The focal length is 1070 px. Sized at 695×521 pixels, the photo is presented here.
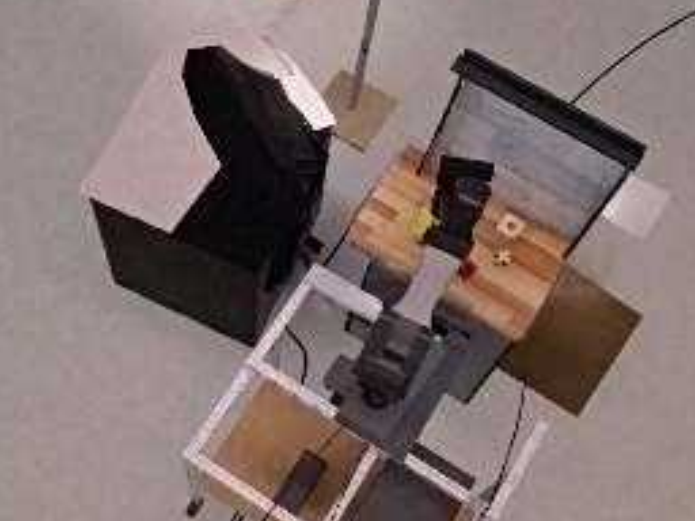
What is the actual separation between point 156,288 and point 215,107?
1.651 ft

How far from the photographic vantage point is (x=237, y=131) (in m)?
2.215

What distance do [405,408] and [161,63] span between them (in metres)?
0.921

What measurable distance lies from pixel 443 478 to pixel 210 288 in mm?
692

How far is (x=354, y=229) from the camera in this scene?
7.001 ft

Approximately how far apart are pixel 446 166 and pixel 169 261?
0.738m

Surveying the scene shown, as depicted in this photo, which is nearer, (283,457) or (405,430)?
(405,430)

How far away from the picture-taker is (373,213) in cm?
215.1

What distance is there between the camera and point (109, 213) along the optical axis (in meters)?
2.183

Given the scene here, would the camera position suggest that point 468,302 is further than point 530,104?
Yes

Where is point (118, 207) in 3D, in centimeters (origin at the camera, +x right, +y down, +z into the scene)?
(-46.8, -10.8, 215.4)

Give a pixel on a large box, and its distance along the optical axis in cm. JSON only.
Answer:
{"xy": [194, 240], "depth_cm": 214.7}

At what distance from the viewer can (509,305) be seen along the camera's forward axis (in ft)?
6.903

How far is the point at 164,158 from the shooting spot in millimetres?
2205

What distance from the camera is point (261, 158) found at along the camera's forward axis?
7.207 feet

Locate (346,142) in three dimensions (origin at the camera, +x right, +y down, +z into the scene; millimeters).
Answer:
(-4, -310, 2814)

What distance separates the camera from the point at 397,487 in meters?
2.013

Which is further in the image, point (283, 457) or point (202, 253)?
point (283, 457)
